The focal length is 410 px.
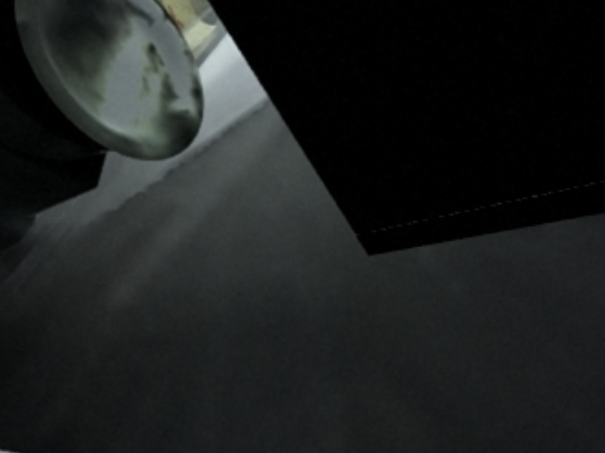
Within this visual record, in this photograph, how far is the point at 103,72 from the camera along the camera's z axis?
0.282 meters

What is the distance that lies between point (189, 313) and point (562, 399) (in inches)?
6.69

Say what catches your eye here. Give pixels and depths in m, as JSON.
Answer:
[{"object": "plate", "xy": [99, 77], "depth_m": 0.278}]

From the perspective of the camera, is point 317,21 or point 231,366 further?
point 231,366

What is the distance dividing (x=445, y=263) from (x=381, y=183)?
42 mm

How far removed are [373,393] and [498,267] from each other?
65 mm

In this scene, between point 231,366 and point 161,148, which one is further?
point 161,148

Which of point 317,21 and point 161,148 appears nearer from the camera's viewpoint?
point 317,21

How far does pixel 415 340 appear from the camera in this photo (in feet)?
0.541

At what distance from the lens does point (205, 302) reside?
0.235 metres

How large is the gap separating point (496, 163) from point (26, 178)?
33.7cm

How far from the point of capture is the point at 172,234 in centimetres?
31.3

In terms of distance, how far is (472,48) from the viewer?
13.0cm

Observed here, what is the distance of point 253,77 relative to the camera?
1.716 ft

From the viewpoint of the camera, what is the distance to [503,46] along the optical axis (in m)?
0.129

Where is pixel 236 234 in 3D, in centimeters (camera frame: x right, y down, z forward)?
(-5.2, 0.3, 27.0)

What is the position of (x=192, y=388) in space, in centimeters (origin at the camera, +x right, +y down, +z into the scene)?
(-5.7, 7.4, 19.5)

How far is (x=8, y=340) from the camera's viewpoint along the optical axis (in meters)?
0.321
